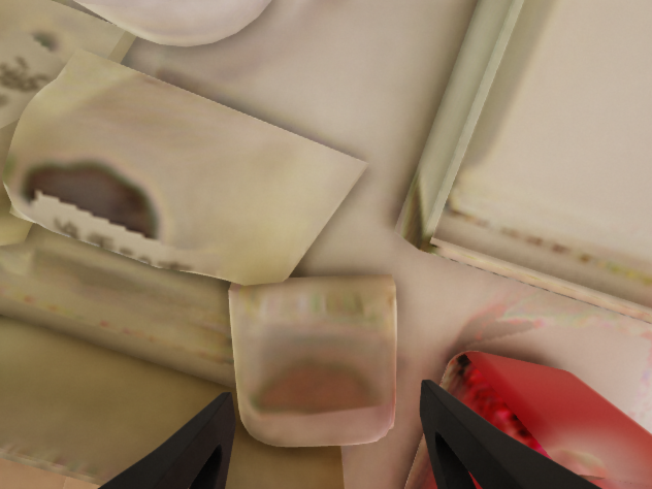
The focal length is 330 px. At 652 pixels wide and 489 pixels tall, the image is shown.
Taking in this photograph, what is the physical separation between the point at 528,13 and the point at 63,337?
0.846ft

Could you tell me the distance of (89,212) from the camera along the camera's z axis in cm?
12.1

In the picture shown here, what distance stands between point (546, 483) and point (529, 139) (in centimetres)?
13.9

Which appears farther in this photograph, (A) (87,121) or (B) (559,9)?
(B) (559,9)

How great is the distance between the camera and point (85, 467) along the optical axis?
0.110 metres

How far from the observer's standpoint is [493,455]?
2.51 inches

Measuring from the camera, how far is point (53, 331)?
16.3 cm

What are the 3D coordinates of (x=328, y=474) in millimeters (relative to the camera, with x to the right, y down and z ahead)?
(1, 99, 143)

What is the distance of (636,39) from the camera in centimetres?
14.1

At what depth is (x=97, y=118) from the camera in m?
0.117

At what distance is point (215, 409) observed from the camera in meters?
0.094

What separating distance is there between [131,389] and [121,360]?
21 mm

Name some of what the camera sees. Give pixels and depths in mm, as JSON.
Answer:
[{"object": "wrapped dark pastry", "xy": [106, 157], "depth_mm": 117}]

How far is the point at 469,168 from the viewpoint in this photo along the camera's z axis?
15.0cm

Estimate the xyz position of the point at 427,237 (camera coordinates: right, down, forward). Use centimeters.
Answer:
(3.6, -0.2, 11.8)

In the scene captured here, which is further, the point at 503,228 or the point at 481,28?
the point at 503,228

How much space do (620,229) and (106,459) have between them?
0.775 feet
